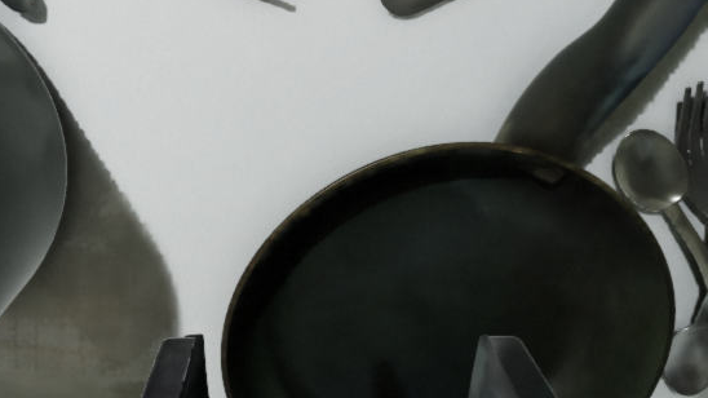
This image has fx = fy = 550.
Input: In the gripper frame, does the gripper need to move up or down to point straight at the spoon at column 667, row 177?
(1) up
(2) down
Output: 2
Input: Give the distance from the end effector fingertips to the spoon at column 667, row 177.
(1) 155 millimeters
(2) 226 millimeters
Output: 2
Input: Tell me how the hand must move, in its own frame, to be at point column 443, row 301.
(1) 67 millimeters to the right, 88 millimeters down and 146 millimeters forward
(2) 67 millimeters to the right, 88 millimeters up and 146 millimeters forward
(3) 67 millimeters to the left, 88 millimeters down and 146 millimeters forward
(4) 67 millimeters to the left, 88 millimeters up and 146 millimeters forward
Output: 1
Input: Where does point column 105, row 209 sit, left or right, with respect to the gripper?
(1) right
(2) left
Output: 2
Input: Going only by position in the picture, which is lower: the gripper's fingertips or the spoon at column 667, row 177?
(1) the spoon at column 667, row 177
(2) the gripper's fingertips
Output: 2
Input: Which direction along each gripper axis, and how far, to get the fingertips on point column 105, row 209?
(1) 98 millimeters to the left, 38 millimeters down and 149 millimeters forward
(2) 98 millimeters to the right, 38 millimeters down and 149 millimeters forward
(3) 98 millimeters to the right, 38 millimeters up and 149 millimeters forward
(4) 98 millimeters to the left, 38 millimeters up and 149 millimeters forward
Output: 1
